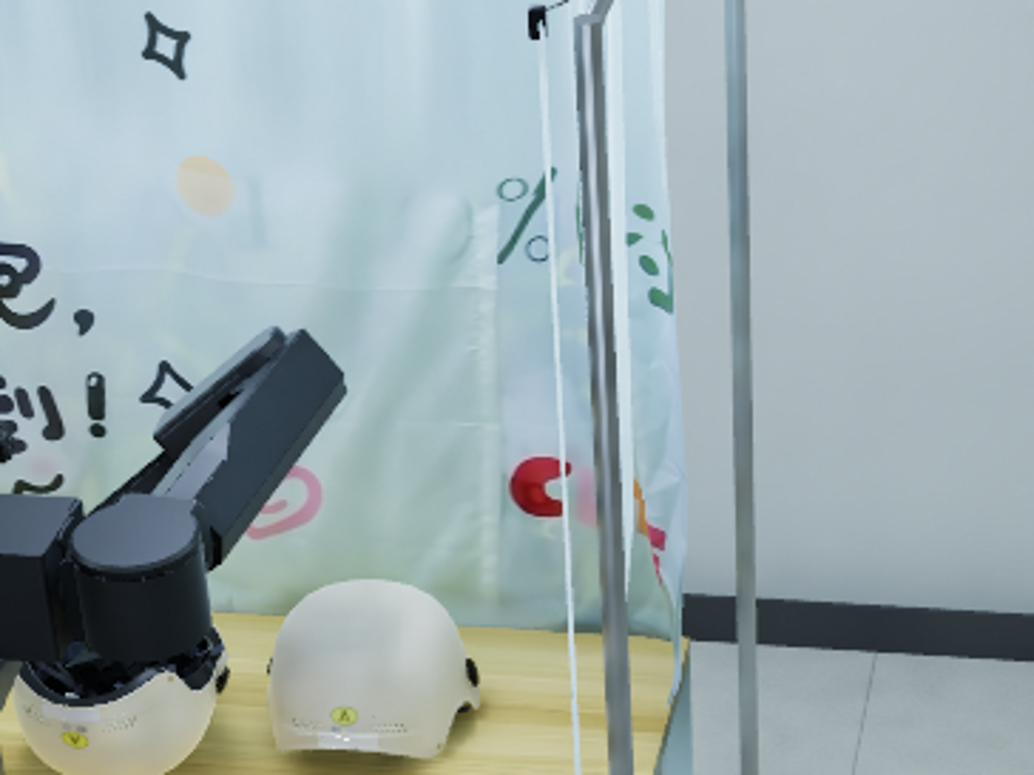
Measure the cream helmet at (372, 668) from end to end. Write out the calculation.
Real size ≈ 22.7 cm
Endpoints: (267, 668), (476, 668)
Size in the image = 476 - 267 = 209 px
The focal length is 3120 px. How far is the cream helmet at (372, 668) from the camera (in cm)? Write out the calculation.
Depth = focal length × real size / size in the image = 3120 × 22.7 / 209 = 338.9 cm
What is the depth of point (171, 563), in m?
2.823
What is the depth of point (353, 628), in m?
3.298
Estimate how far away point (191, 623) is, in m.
2.870
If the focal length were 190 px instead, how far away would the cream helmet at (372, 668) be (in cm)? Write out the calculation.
Depth = focal length × real size / size in the image = 190 × 22.7 / 209 = 20.6 cm
